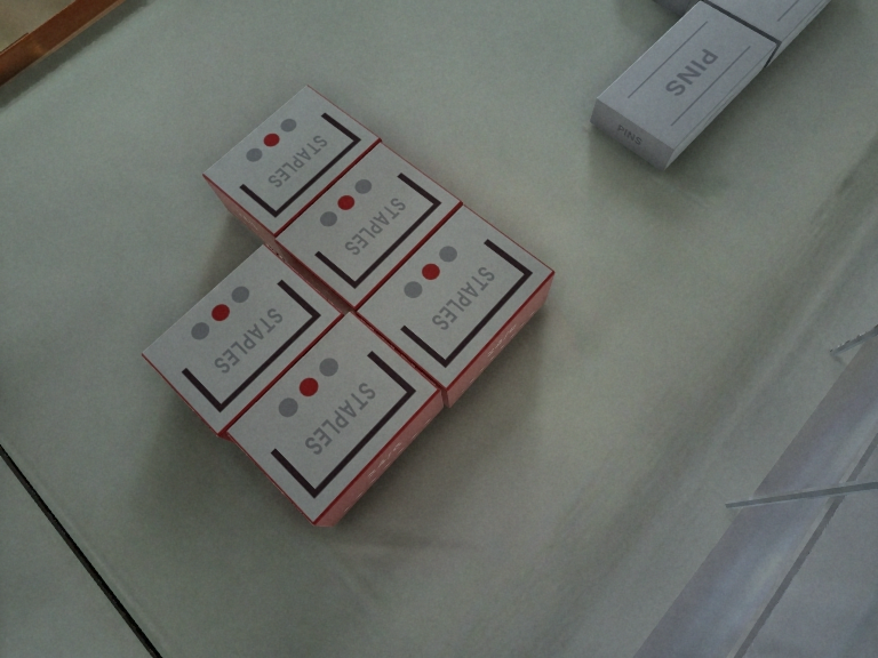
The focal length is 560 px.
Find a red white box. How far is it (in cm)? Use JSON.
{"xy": [296, 166], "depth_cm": 20.0}
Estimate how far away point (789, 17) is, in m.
0.226
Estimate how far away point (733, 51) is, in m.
0.222
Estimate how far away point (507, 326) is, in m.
0.176
